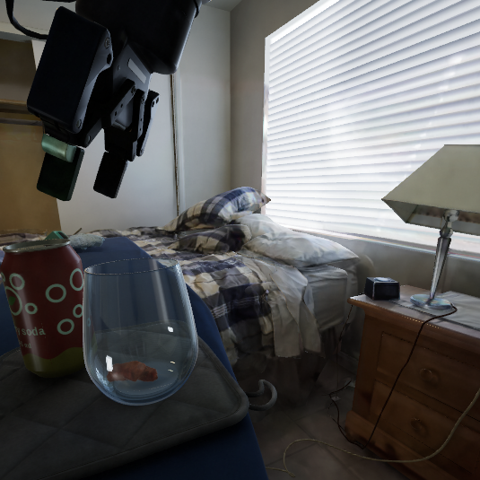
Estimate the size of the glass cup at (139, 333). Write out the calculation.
Actual size ≈ 12.2 cm
Edge pixels: (133, 259), (145, 404)
Size in the image = √((145 − 133)² + (404 − 259)²) = 145 px
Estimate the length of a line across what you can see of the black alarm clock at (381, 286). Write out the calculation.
Actual size ≈ 8.7 cm
Edge pixels: (381, 278), (381, 300)
Size in the image = 300 − 278 = 22 px
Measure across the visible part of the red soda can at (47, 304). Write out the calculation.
Actual size ≈ 12.9 cm
Edge pixels: (36, 240), (60, 376)
Size in the image = √((60 − 36)² + (376 − 240)²) = 138 px
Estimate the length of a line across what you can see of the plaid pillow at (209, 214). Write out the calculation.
Actual size ≈ 78.8 cm
Edge pixels: (167, 231), (264, 194)
Size in the image = √((264 − 167)² + (231 − 194)²) = 104 px
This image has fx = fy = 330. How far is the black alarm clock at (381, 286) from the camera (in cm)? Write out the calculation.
Distance = focal length × actual size / size in the image = 330 × 8.7 / 22 = 130.5 cm
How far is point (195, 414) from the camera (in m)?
0.24
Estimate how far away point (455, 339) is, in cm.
99.1
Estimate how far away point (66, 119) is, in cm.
18.5
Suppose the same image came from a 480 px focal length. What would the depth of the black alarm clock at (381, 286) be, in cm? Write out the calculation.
Distance = focal length × actual size / size in the image = 480 × 8.7 / 22 = 189.8 cm
